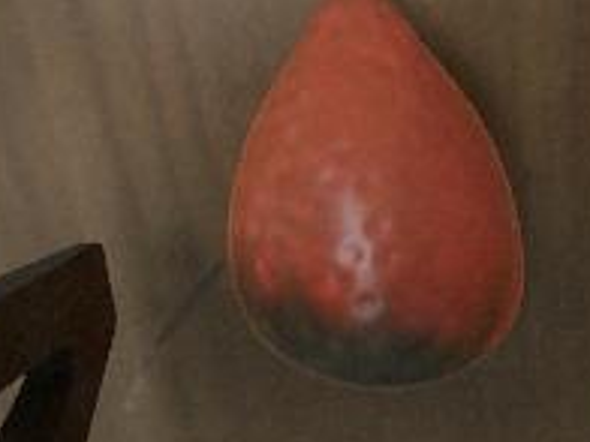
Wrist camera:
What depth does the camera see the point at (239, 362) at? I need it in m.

0.147 m

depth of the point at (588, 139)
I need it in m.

0.118 m

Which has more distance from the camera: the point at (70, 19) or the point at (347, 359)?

the point at (70, 19)

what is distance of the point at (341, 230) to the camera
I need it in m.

0.089 m

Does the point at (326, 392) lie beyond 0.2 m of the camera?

no

